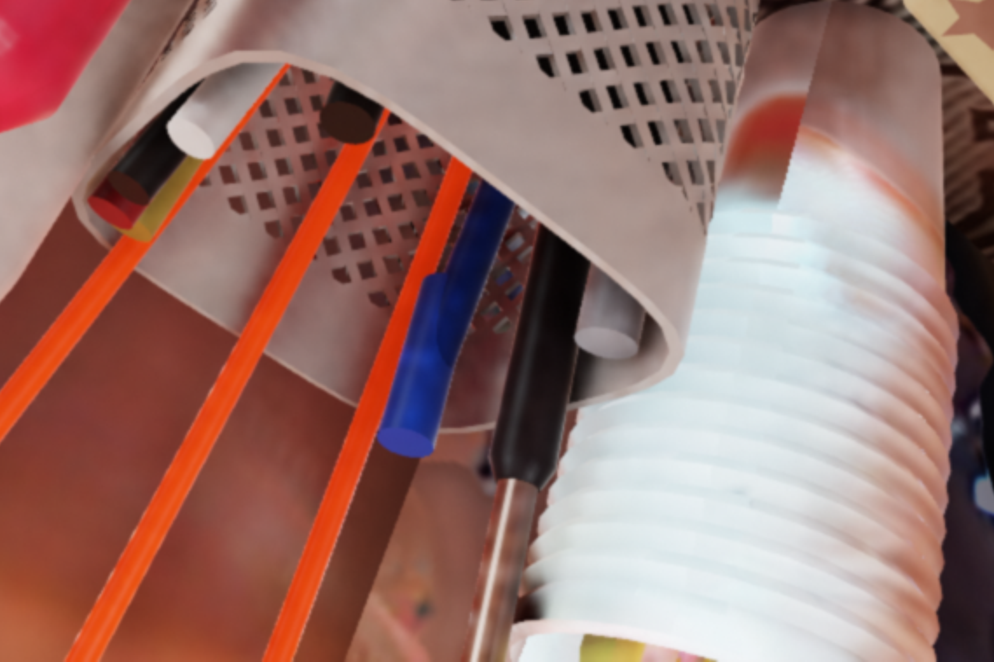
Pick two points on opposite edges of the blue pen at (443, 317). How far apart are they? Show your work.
True size ≈ 1.2 cm
Endpoints: (414, 307), (469, 326)
Apparent size = sqrt((469 - 414)^2 + (326 - 307)^2) = 58 px
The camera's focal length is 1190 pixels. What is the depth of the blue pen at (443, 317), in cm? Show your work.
Distance = focal length * true size / apparent size = 1190 * 1.2 / 58 = 24.6 cm
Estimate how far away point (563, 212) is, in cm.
17.2
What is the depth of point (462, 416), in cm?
24.1
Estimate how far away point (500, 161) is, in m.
0.167
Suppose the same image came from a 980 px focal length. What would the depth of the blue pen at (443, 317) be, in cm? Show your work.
Distance = focal length * true size / apparent size = 980 * 1.2 / 58 = 20.3 cm
